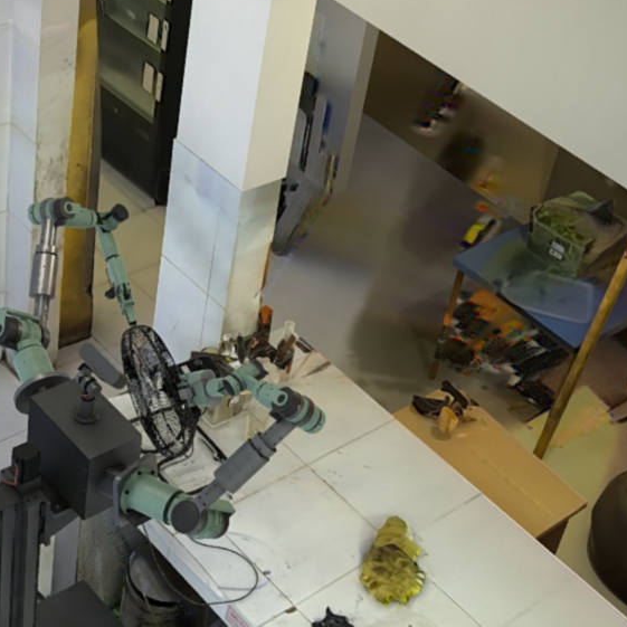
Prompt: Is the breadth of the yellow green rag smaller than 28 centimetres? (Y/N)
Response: Y

